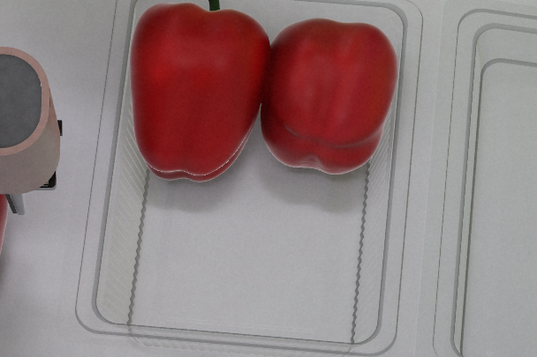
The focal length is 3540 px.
How wide does the red pepper at (227, 59) measure?
Somewhere near 0.07 metres.

